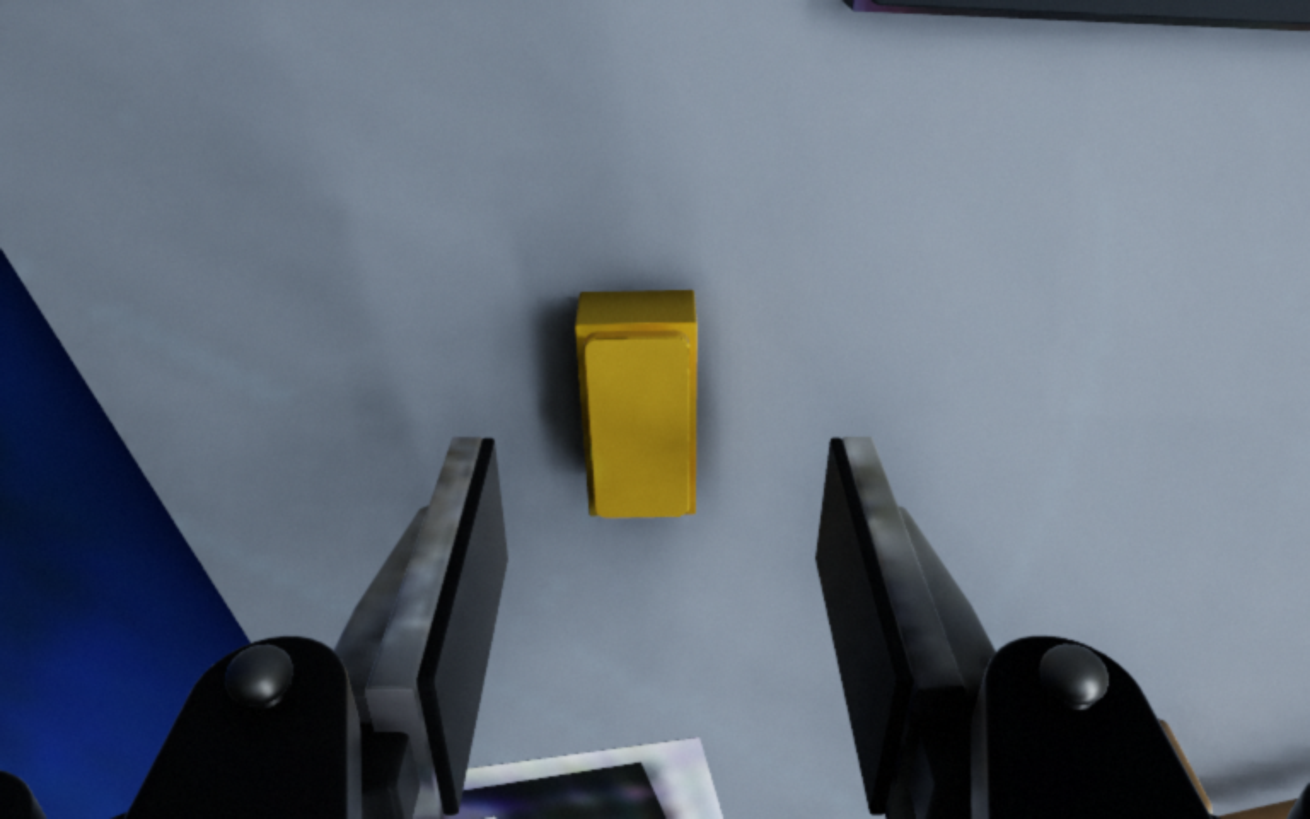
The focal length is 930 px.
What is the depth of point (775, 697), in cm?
17.3
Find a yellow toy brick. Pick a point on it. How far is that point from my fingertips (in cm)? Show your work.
Where the fingertips would meet: pixel (661, 505), depth ≈ 11.6 cm
Yellow toy brick: pixel (626, 342), depth ≈ 11.9 cm
Ahead = object depth - fingertip depth = 11.9 - 11.6 = 0.3 cm
Right of the fingertips ≈ -0.4 cm
Down from the fingertips ≈ -2.0 cm
Straight-line distance = √(ahead² + right² + down²) = √(0.3² + (-0.4)² + (-2.0)²) = 2.1 cm
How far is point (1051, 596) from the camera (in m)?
0.159
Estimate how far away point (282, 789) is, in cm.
6.4
